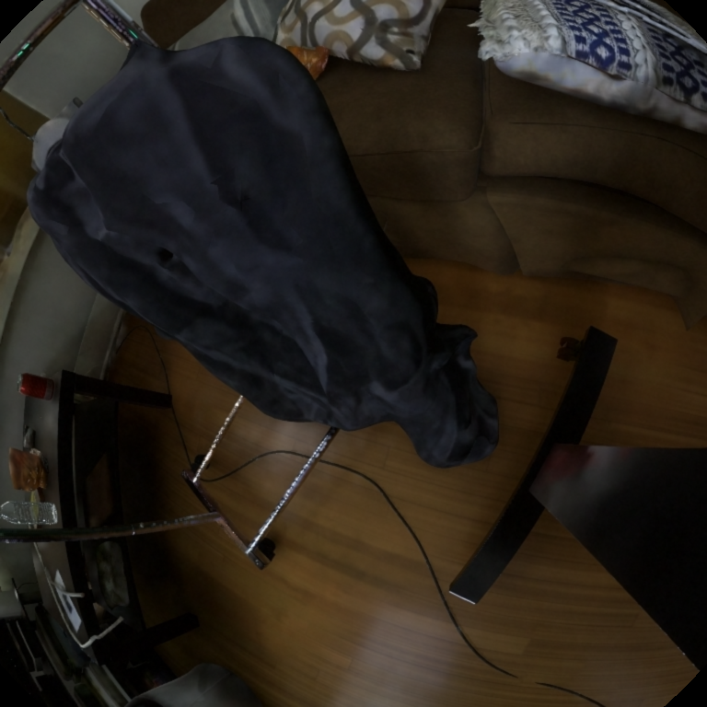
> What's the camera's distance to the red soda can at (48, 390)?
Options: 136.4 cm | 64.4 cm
64.4 cm
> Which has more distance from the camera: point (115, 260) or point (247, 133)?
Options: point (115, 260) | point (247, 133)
point (115, 260)
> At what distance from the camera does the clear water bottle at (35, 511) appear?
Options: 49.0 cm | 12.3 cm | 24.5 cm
49.0 cm
